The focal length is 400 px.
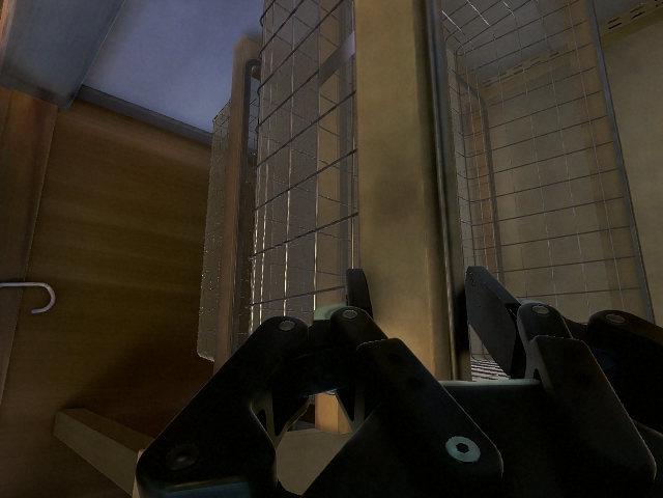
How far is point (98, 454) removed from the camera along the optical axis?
55.6 centimetres

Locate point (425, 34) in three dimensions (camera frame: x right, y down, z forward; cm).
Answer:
(4.0, -9.2, 17.4)

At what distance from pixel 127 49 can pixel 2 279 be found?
50.0 centimetres

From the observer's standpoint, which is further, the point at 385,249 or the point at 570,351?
the point at 385,249

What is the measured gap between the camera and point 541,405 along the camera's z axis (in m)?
0.09

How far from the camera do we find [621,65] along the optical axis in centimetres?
69.2

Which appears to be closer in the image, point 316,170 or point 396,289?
point 396,289

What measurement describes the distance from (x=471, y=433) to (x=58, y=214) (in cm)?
99.0

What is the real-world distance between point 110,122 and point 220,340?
2.219ft

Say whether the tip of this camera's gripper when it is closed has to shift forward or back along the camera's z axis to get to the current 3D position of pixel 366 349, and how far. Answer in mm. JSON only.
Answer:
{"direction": "back", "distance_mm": 73}

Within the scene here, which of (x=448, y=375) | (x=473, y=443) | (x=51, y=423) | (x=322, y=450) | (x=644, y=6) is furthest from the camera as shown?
(x=51, y=423)

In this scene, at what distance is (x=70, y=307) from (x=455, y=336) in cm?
91.4

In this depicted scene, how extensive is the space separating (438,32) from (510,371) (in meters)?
0.14

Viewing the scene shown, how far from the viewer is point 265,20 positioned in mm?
338

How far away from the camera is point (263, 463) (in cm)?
6.9

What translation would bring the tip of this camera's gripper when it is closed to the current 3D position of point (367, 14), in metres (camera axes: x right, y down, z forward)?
(-0.016, -0.126, 0.023)

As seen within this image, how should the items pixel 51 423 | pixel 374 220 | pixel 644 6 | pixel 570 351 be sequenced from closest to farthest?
1. pixel 570 351
2. pixel 374 220
3. pixel 644 6
4. pixel 51 423

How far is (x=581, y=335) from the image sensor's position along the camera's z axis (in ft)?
0.38

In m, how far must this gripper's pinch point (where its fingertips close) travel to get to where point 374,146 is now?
0.06

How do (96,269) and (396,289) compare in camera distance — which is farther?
(96,269)

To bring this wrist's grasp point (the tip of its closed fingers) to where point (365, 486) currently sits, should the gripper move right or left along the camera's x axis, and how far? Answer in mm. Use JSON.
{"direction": "left", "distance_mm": 28}

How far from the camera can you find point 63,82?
804mm

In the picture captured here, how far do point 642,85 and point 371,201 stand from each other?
0.74 m

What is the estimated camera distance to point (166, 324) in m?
0.96

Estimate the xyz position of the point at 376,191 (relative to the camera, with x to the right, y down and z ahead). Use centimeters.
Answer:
(1.9, -2.4, 16.7)

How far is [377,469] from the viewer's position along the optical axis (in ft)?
0.23

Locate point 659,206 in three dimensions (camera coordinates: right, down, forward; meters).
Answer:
(0.502, -0.064, 0.618)
